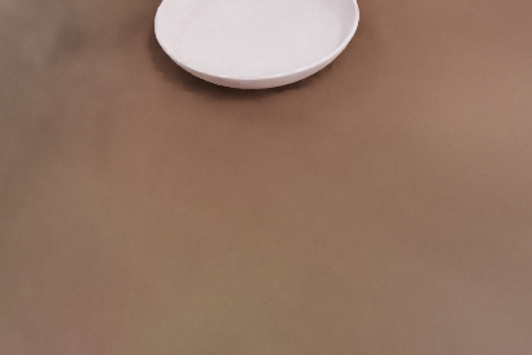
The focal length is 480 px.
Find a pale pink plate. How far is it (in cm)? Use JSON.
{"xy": [314, 18], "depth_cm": 45.6}
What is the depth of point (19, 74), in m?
0.424
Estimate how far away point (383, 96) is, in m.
0.391
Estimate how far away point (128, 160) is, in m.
0.355
